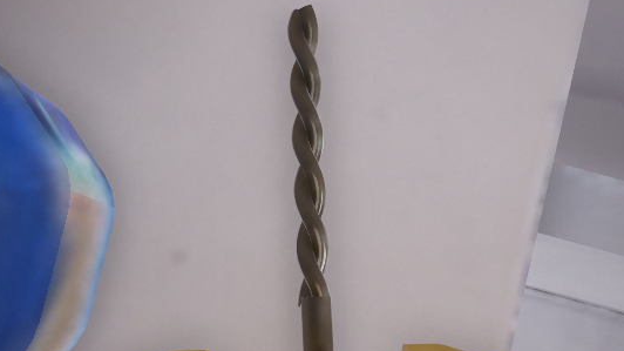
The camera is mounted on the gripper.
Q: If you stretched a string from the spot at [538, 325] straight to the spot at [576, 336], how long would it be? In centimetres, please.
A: 1.8
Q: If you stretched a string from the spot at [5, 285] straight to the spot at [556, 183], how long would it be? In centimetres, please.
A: 11.8
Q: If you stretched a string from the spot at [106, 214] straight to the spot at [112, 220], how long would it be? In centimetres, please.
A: 0.4
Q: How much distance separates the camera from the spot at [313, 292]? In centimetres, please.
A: 10.3
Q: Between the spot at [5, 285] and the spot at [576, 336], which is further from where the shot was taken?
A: spot at [576, 336]
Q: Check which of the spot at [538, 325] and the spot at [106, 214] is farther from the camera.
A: spot at [538, 325]
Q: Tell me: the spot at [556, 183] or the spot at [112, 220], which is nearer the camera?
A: spot at [112, 220]
